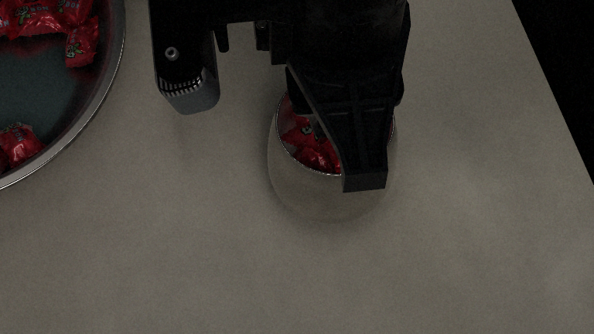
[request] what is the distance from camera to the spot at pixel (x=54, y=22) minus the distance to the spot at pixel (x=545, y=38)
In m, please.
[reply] -0.611 m
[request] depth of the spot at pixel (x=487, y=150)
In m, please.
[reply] 0.797 m
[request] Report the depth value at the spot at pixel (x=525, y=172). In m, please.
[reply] 0.790 m
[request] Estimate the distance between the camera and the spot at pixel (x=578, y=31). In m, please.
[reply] 1.428 m
